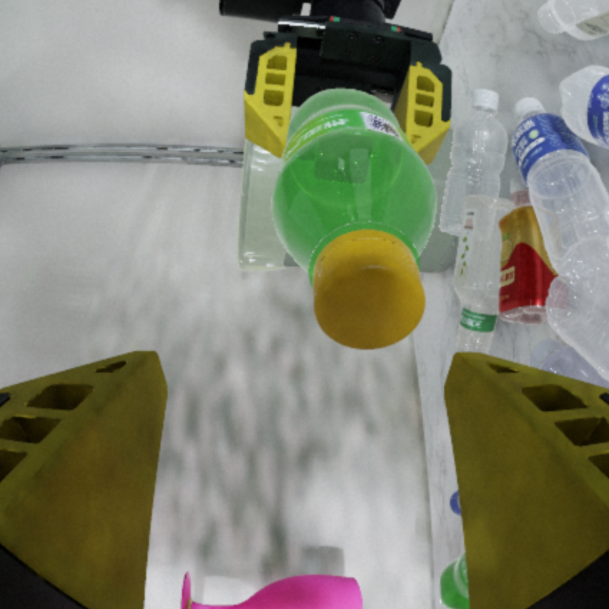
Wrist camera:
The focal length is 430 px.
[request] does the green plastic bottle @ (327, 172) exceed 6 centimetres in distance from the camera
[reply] Yes
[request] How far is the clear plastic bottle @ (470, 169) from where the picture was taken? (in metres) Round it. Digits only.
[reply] 0.42
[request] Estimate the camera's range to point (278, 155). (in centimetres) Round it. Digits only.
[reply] 22
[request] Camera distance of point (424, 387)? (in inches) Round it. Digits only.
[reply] 24
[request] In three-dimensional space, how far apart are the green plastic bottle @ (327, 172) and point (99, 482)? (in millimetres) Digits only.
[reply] 107
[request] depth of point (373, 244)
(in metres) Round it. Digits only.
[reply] 0.11
